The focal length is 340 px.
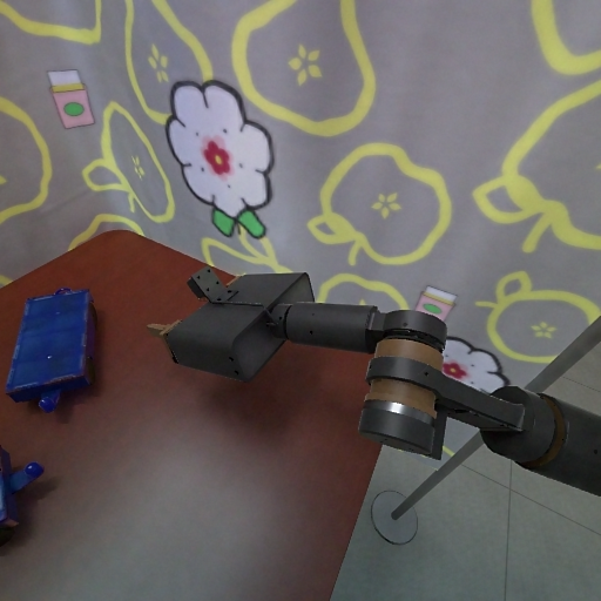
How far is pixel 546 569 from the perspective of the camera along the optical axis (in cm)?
94.4

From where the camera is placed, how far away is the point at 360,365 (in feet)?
1.567

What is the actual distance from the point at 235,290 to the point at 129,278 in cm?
28.4

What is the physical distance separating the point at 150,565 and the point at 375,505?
87.7 centimetres

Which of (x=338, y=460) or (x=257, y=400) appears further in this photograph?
(x=257, y=400)

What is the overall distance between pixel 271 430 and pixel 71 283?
0.404 m

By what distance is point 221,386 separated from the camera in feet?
1.423

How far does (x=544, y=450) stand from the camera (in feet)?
0.795

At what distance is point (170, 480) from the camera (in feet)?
1.153

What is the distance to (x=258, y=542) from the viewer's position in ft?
1.052

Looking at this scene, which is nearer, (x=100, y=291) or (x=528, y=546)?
(x=100, y=291)

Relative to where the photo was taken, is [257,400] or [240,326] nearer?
[240,326]

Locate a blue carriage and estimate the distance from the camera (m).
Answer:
(72, 332), 0.419 m

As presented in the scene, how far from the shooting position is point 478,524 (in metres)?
1.009

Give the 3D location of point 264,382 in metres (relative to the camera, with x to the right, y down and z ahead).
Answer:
(-0.047, 0.108, 0.445)

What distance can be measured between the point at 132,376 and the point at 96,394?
43 millimetres

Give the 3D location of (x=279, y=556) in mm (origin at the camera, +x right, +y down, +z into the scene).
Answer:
(-19, 239, 314)

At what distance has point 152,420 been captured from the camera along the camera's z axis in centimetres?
39.4
